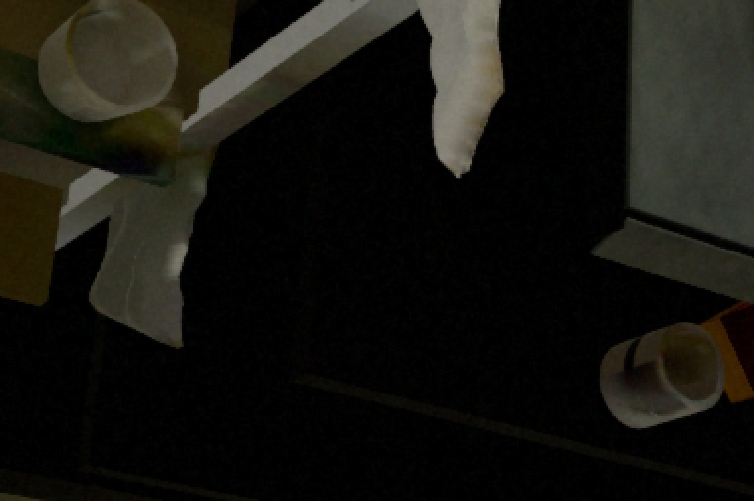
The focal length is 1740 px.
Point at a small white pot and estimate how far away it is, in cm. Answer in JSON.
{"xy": [109, 62], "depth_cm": 139.7}
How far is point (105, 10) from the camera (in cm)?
135.3
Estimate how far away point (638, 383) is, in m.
1.64
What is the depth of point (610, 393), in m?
1.67
